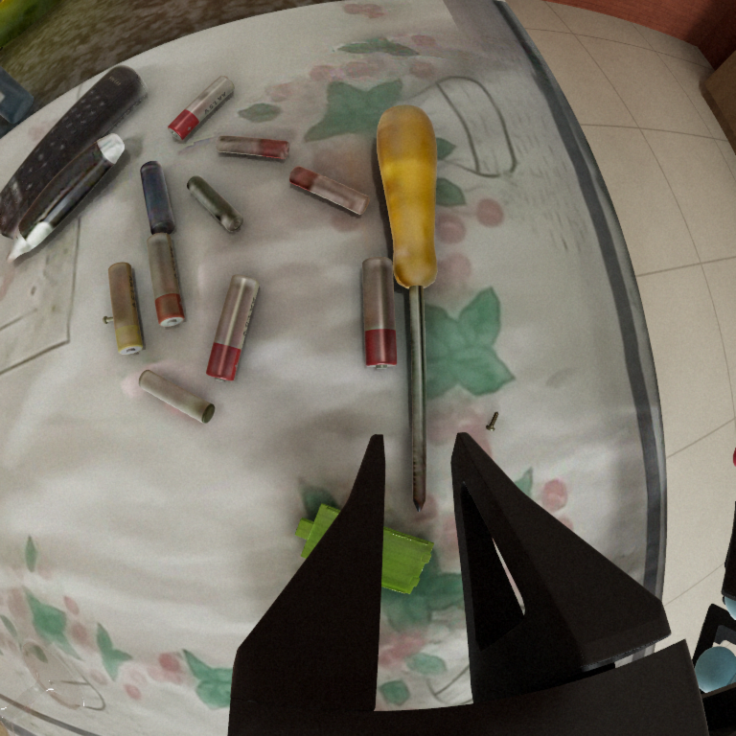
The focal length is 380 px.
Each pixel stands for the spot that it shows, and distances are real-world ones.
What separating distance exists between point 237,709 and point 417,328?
0.150m

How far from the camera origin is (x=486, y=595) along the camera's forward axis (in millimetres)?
86

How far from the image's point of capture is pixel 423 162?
0.510 feet

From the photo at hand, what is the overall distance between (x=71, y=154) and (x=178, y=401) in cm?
20.0

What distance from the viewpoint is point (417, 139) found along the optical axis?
15.4 centimetres

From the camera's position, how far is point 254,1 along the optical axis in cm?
20.0

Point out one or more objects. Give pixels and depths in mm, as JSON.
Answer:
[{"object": "clear stemmed glass", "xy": [57, 664], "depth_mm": 157}, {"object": "dark blue battery", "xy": [152, 192], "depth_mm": 170}, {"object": "dark green battery", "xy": [224, 208], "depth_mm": 172}, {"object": "slim battery", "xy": [269, 148], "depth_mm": 175}, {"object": "yellow handled screwdriver", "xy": [408, 157], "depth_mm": 154}]

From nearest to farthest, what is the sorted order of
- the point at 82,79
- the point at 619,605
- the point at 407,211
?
the point at 619,605, the point at 407,211, the point at 82,79

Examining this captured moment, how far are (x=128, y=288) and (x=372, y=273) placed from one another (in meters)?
0.129

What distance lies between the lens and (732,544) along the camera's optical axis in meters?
0.097

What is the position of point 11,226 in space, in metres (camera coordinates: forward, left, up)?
(0.169, 0.251, 0.100)

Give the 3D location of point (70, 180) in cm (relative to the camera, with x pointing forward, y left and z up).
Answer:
(16.2, 18.3, 11.5)

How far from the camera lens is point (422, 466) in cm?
16.4

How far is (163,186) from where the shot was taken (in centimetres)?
17.5

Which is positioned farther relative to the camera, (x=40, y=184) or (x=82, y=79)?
(x=82, y=79)

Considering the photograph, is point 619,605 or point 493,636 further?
point 493,636

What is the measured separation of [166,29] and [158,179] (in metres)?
0.197

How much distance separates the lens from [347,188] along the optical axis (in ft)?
0.566
